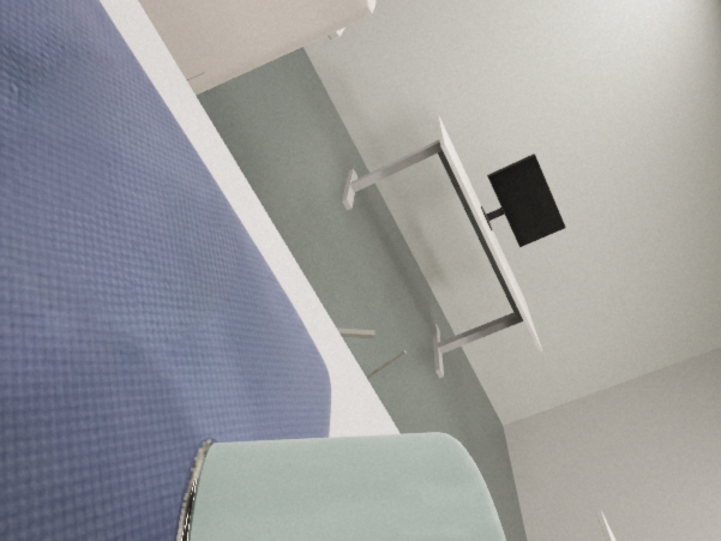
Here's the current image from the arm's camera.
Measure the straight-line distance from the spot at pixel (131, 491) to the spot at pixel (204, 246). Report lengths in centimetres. Close to 21.3 cm.
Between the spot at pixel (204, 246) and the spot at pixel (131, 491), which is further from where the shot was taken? The farther one is the spot at pixel (204, 246).
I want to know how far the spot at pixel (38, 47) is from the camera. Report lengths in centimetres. That's 40.4 cm.
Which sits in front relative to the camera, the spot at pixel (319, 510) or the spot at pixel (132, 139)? The nearer one is the spot at pixel (319, 510).
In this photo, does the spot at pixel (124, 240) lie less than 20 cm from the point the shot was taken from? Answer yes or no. no
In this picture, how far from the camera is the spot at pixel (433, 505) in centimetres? The spot at pixel (433, 505) sits about 19.6 cm away.
